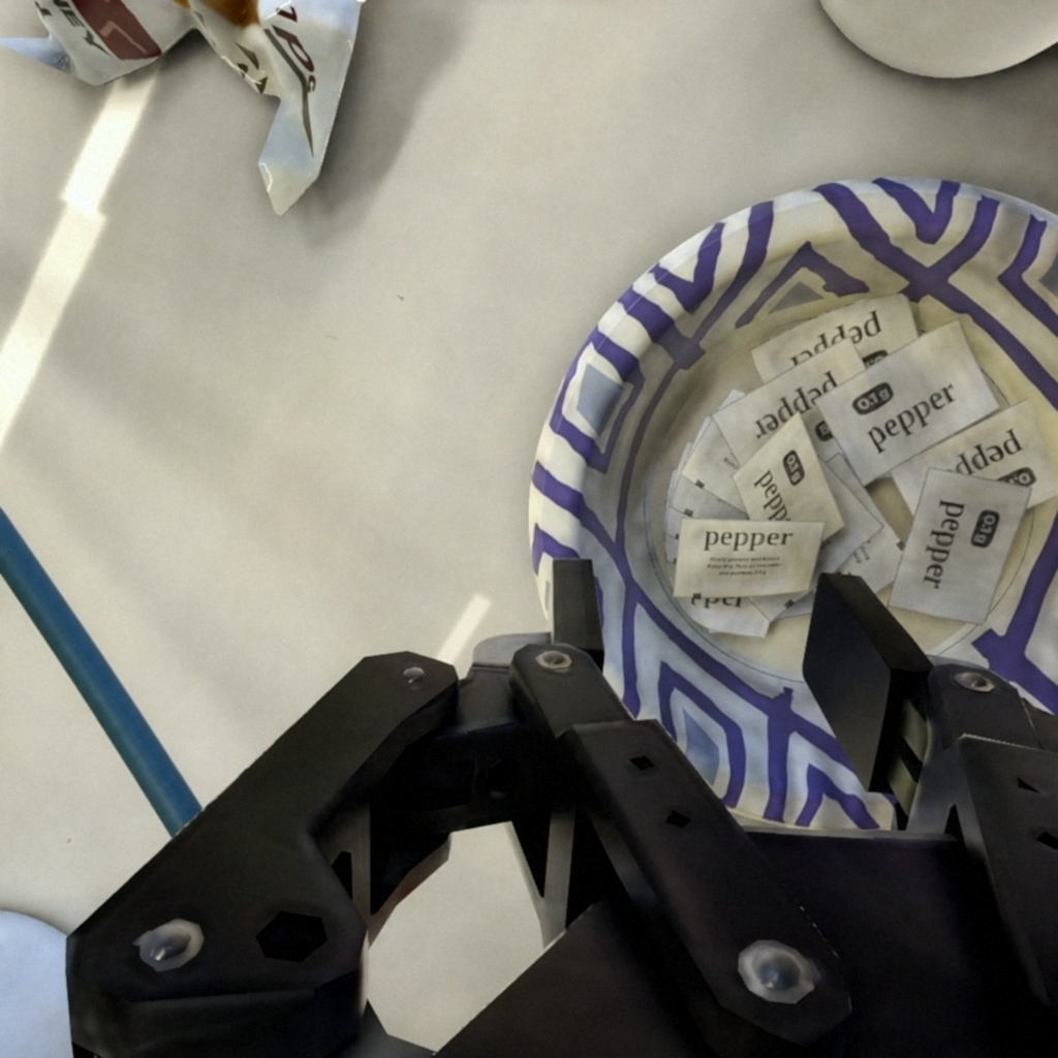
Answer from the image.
Measured across, the pepper packet at pixel (756,560) comes to 0.8 inches.
The real-world length of the pepper packet at pixel (756,560) comes to approximately 1.3 inches.
The pepper packet at pixel (756,560) lies at roughly 9.0 inches from the camera.
